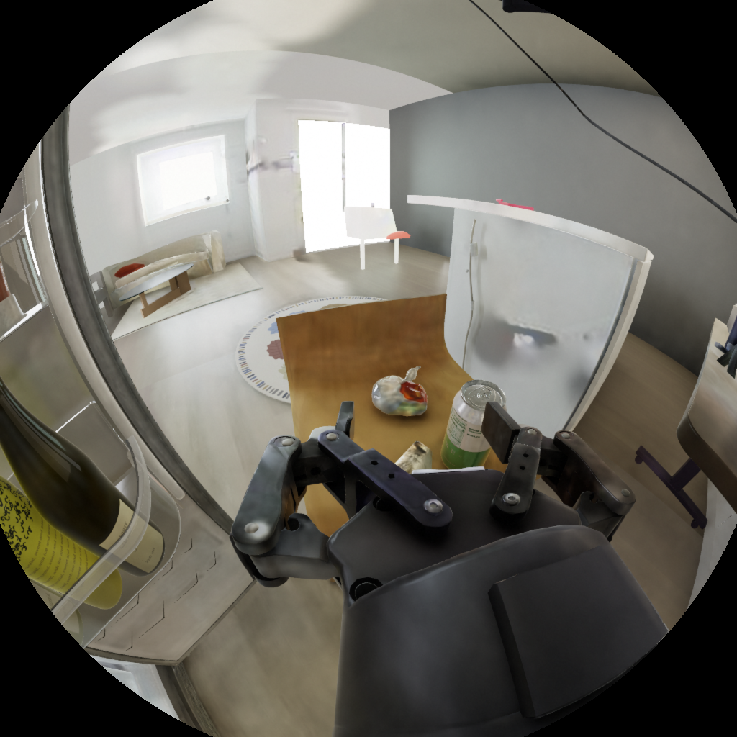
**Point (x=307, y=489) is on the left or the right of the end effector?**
left

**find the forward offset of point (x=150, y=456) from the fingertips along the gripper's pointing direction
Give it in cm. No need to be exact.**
It's 4 cm.

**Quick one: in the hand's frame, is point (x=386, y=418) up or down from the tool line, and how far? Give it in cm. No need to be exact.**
Go 14 cm down.

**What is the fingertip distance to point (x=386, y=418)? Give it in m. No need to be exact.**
0.28 m in a straight line.

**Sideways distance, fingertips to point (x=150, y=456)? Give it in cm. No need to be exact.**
28 cm to the left, approximately.

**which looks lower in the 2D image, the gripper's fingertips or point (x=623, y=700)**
Point (x=623, y=700) is lower in the 2D image.

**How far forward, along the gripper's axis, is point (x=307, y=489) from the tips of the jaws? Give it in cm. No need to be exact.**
11 cm forward.

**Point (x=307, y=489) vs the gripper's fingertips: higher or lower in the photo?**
Point (x=307, y=489) is lower in the photo.

